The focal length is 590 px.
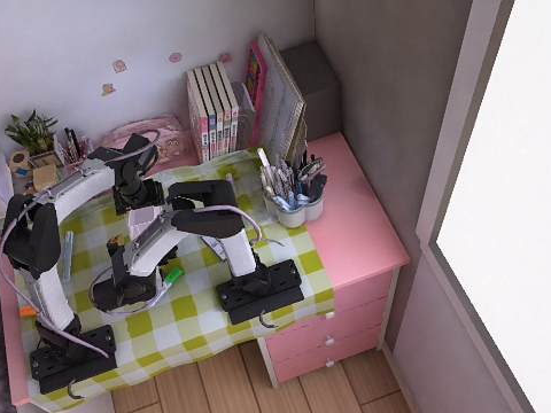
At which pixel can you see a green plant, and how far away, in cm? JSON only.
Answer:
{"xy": [46, 154], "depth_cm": 146.1}

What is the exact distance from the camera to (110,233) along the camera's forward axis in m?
1.526

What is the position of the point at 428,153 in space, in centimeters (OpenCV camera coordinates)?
(28.3, -9.9, 110.2)

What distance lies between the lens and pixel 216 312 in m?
1.390

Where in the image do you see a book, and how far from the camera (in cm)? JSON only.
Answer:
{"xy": [232, 100], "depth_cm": 143.4}

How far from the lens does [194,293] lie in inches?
55.90

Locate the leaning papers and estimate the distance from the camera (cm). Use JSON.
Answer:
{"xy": [273, 83], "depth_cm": 141.9}

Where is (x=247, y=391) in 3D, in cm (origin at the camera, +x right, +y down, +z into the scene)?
(-9.7, 64.0, 203.1)

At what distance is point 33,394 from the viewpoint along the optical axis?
4.339 ft

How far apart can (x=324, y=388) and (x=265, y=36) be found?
1.190 metres

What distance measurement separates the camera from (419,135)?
111.6 centimetres

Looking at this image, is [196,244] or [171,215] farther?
[196,244]

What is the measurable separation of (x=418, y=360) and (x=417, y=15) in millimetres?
1058

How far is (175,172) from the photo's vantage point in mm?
1583

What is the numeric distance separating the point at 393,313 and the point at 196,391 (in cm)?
75.3

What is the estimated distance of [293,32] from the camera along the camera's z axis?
1.529 m

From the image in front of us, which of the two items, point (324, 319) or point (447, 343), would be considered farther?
point (324, 319)

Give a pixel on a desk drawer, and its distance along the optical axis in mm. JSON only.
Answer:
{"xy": [366, 318], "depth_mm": 1745}

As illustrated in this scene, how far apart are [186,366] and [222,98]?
107.8 cm

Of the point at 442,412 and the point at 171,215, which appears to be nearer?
the point at 171,215

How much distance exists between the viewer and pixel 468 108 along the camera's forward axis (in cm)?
87.1
